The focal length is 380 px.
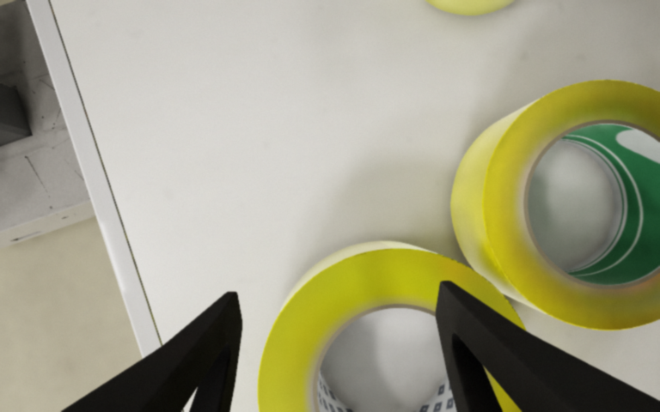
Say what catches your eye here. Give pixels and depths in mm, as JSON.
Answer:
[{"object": "yellow tape roll", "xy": [496, 169], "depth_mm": 179}]

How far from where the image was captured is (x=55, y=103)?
87.0 centimetres

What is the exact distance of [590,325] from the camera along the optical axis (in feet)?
0.582

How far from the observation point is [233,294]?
108mm

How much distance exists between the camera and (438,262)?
178mm

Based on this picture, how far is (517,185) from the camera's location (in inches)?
7.03

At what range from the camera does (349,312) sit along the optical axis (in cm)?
17.7

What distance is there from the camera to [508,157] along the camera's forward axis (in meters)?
0.179

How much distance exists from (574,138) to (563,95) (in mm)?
45

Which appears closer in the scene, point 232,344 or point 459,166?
point 232,344

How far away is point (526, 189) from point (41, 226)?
112.0 centimetres

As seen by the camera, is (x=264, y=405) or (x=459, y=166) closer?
(x=264, y=405)

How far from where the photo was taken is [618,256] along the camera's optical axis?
0.207m

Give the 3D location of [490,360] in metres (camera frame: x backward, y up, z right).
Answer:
(-0.078, -0.032, 0.033)

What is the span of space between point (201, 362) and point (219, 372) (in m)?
0.020

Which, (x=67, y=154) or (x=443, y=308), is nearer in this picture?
(x=443, y=308)

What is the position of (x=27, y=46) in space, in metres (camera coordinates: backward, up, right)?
(-0.872, 0.368, -0.697)

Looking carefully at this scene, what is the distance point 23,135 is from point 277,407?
98.8 cm
